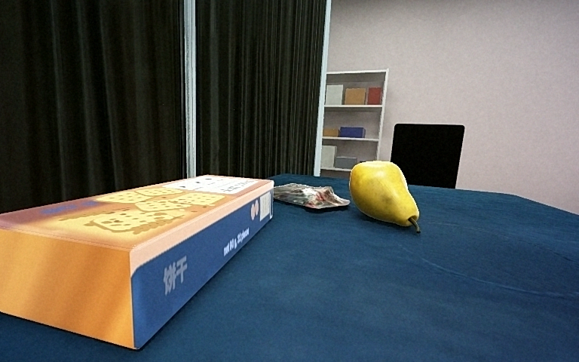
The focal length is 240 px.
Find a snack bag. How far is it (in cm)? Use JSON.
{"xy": [312, 195], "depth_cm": 35.5}
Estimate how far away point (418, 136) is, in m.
1.539
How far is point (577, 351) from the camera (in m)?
0.116
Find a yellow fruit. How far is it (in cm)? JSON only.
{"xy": [392, 196], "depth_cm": 27.9}
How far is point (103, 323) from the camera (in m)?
0.103
